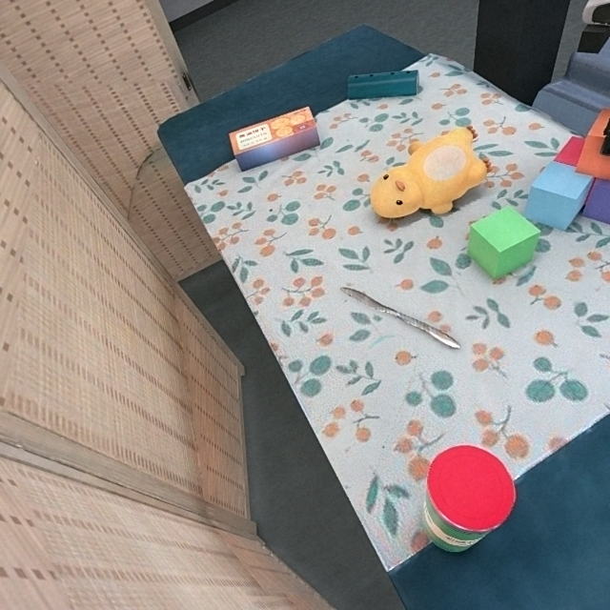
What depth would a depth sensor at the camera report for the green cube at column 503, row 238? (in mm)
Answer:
632
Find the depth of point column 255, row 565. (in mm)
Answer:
860
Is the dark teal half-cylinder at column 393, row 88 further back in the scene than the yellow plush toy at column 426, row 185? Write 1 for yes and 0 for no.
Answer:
1
